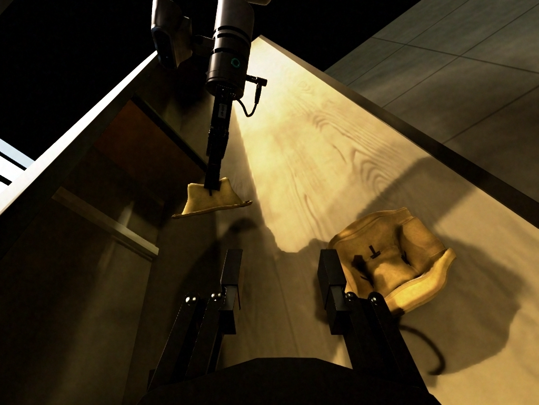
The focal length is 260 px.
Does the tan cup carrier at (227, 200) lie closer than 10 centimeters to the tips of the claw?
No.
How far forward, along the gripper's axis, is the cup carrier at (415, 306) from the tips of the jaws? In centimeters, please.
Roughly 5.3 centimeters ahead of the tips.
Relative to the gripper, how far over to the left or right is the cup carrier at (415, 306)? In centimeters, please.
Best guess: 12.4 centimeters to the right.
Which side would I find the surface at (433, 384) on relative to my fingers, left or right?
Right, I think.
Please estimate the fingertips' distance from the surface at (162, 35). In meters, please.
My estimate: 0.406 meters.
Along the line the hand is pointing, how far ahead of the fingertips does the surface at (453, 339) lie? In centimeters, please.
3.7 centimeters in the pointing direction.
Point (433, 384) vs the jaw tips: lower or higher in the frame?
In the frame, point (433, 384) appears lower than the jaw tips.
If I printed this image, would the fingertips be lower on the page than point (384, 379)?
No.
